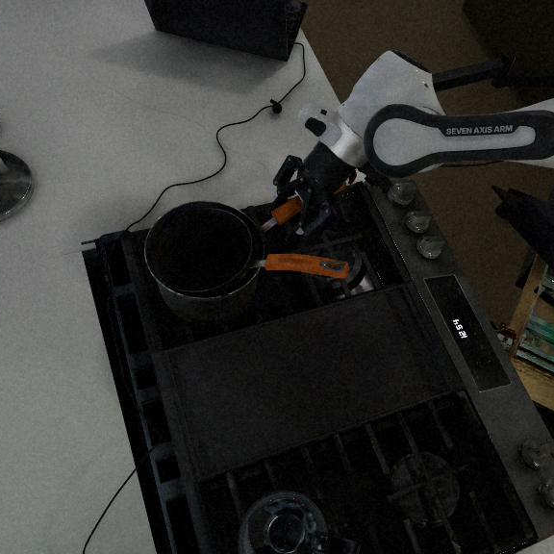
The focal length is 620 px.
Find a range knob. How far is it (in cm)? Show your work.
Position in the image: (537, 456)
Endpoints: (539, 440), (539, 469)
Size in the image = 469 - 440 = 29 px
True size ~ 5.1 cm
Distance = focal length * true size / size in the image = 620 * 5.1 / 29 = 109.0 cm
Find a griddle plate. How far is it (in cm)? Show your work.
Position in the image: (258, 368)
Endpoints: (168, 420), (442, 343)
Size in the image = sqrt((442 - 168)**2 + (420 - 343)**2) = 285 px
True size ~ 49.4 cm
Distance = focal length * true size / size in the image = 620 * 49.4 / 285 = 107.5 cm
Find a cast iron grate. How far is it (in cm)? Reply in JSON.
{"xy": [506, 486], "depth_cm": 102.9}
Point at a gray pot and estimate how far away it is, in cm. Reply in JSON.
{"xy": [223, 310], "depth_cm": 104.2}
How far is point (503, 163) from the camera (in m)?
2.69
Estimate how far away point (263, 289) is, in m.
1.20
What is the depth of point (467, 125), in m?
0.81
